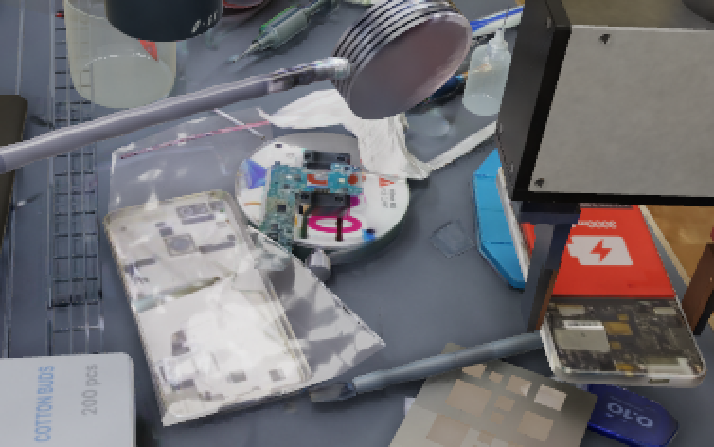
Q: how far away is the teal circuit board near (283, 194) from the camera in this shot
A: 24.5 in
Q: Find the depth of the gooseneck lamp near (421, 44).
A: 18.2 in
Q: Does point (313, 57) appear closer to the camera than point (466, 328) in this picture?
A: No
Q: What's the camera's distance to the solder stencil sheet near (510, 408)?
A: 21.4 in
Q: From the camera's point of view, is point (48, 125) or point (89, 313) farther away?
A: Point (48, 125)
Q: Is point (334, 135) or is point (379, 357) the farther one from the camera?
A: Point (334, 135)
